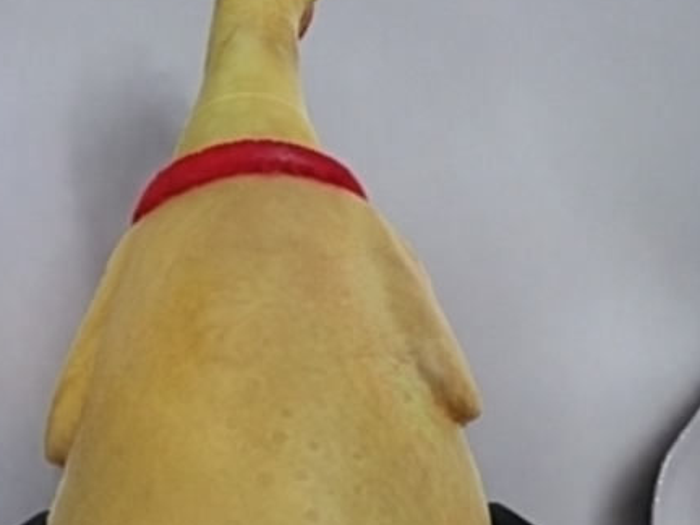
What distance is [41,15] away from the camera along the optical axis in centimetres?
31.4

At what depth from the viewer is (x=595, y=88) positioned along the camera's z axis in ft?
1.034

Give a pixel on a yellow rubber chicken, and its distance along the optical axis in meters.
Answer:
(242, 334), 0.093 meters

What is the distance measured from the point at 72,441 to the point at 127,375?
0.019 m

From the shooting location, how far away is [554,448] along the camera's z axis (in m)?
0.235

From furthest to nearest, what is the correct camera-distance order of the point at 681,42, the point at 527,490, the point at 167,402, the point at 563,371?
1. the point at 681,42
2. the point at 563,371
3. the point at 527,490
4. the point at 167,402

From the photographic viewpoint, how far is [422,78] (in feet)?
1.003

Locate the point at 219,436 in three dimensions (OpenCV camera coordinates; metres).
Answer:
(-0.017, 0.023, 0.082)

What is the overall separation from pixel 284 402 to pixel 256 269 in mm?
24

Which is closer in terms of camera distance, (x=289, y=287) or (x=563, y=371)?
(x=289, y=287)

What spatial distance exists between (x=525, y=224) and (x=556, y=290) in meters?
0.032

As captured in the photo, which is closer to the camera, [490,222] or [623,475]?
[623,475]

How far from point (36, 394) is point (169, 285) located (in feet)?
0.531

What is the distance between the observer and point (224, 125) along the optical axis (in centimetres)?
13.0

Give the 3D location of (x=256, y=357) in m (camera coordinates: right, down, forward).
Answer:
(-0.013, 0.013, 0.090)

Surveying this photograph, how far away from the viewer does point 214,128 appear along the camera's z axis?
0.130 metres

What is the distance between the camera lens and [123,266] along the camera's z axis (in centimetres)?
11.9

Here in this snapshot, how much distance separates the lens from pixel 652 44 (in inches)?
13.24
